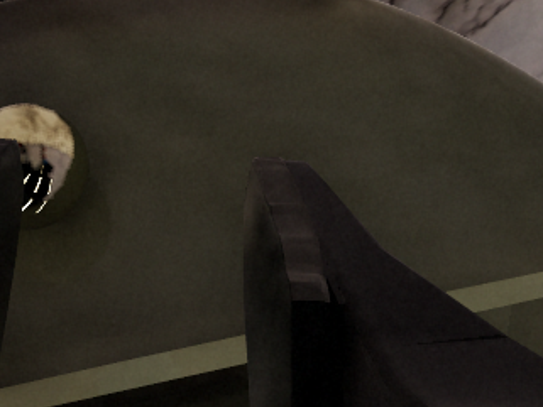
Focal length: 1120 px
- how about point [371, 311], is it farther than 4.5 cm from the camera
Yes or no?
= Yes
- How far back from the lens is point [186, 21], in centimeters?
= 22.1
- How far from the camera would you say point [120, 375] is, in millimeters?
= 185
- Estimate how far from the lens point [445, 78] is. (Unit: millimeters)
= 207
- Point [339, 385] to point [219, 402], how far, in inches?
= 10.3
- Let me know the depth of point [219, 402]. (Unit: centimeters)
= 35.6
